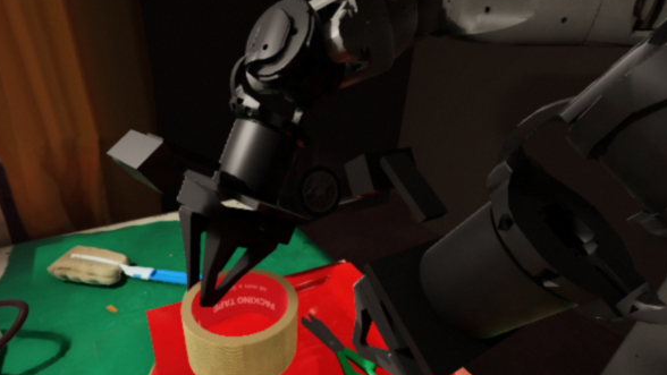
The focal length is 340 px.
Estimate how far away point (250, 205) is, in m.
0.24
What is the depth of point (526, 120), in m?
0.13
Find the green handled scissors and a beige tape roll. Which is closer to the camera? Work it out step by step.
Green handled scissors: pixel (364, 365), depth ~ 30.9 cm
Beige tape roll: pixel (260, 352), depth ~ 24.1 cm
Depths: 24.1 < 30.9
Closer to the camera: beige tape roll
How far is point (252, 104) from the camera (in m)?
0.25
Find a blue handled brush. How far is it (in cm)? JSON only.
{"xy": [81, 266], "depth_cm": 43.1}
